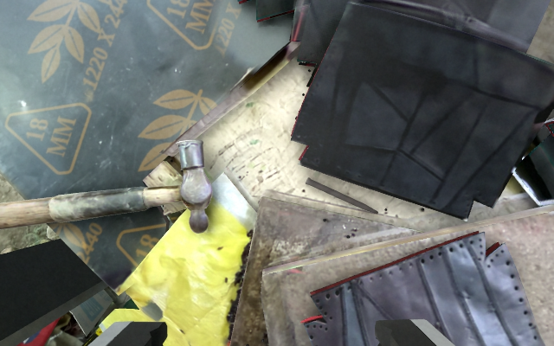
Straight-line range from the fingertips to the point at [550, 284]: 33.8 centimetres.
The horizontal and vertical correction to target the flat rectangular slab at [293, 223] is 2.3 centimetres right and 0.4 centimetres up.
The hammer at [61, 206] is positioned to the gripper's left.
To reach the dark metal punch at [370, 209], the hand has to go right.
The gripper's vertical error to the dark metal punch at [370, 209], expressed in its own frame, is 1.8 centimetres up.
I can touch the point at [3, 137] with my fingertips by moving 29.1 centimetres left, 9.8 centimetres up and 20.0 centimetres forward.
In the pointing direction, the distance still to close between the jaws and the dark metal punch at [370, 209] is 21.1 centimetres.
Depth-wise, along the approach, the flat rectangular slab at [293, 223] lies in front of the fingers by 19.9 centimetres.
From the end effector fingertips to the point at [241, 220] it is 21.0 centimetres.
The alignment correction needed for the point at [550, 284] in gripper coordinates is 28.3 centimetres right and 5.4 centimetres down.
